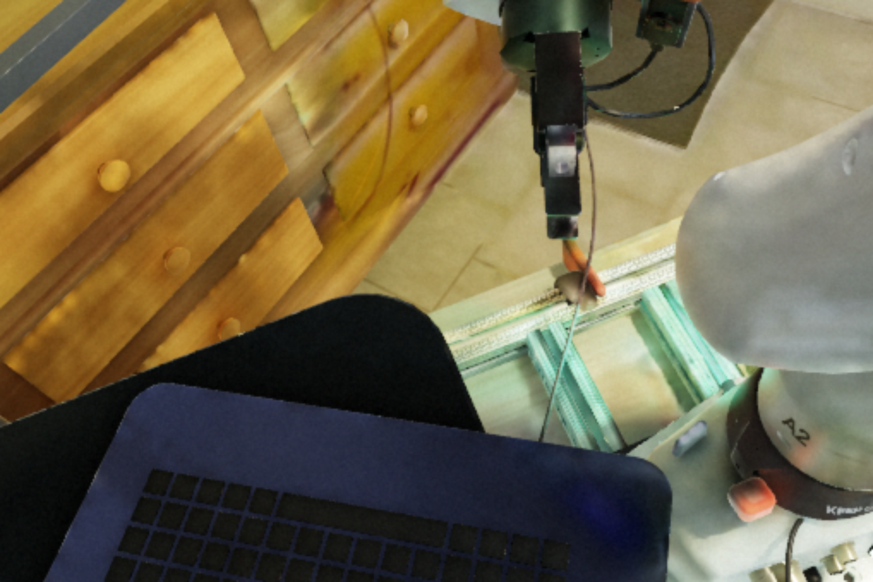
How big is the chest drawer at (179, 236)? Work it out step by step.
Actual size ~ 50.3 cm
Opposite edges: (32, 384), (274, 142)
Size in pixels = sqrt((274 - 32)**2 + (384 - 142)**2) = 342 px
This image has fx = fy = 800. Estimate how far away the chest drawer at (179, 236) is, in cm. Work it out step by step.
Depth = focal length * actual size / size in pixels = 800 * 50.3 / 342 = 117.7 cm
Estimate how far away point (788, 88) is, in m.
1.933
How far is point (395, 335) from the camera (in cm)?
60.8
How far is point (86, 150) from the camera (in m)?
1.027
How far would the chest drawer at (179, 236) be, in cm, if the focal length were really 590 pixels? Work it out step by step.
Depth = focal length * actual size / size in pixels = 590 * 50.3 / 342 = 86.8 cm
